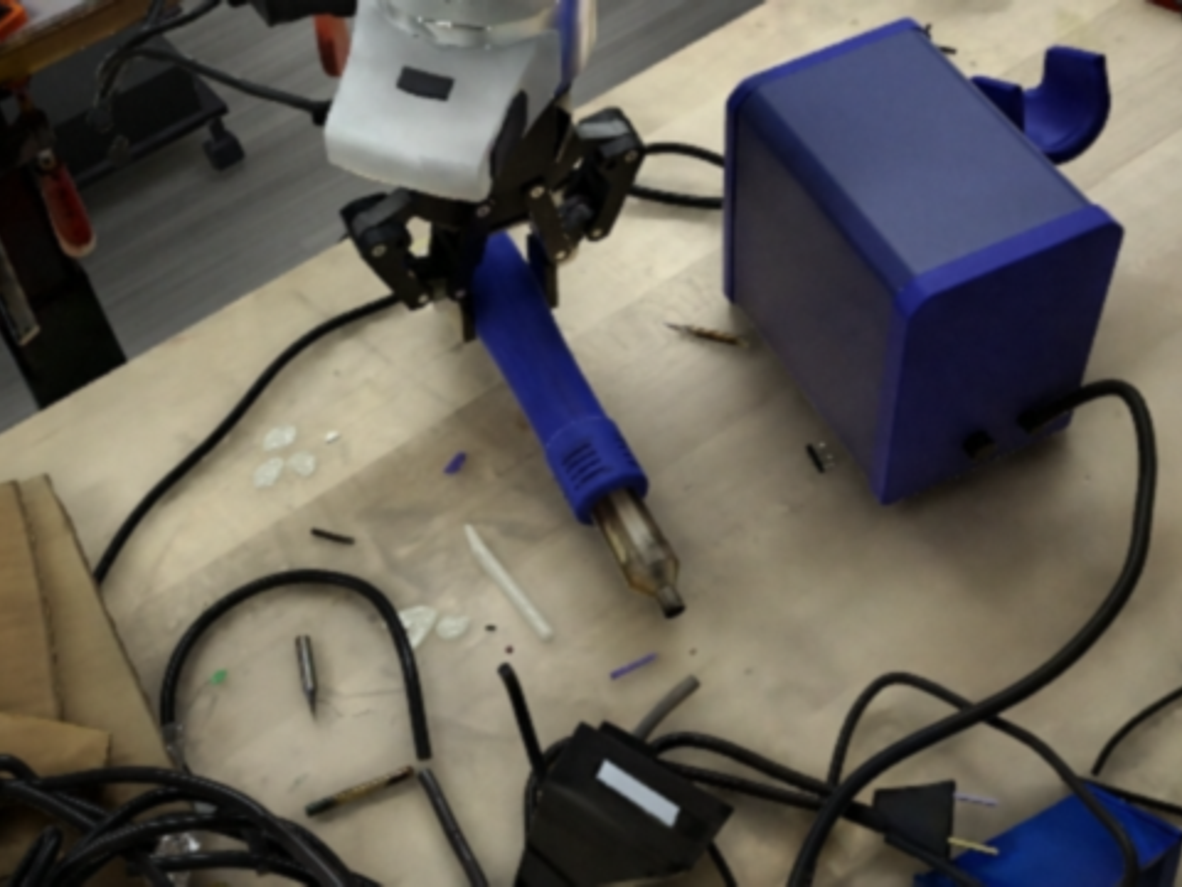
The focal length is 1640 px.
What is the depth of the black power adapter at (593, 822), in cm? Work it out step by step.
True span ≈ 6.0 cm
Opposite edges: (541, 791), (680, 874)
Apparent span = √((680 - 541)² + (874 - 791)²) = 162 px
Distance from the camera = focal length · true span / apparent span = 1640 · 6.0 / 162 = 60.7 cm
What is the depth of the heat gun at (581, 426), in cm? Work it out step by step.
True span ≈ 3.2 cm
Opposite edges: (543, 448), (605, 414)
Apparent span = √((605 - 543)² + (448 - 414)²) = 71 px
Distance from the camera = focal length · true span / apparent span = 1640 · 3.2 / 71 = 73.9 cm
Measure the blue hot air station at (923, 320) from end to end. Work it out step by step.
True span ≈ 20.2 cm
Opposite edges: (923, 29), (923, 490)
Apparent span = 490 - 29 = 461 px
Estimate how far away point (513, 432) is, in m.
0.787
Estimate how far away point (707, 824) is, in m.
0.621
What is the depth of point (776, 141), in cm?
69.7
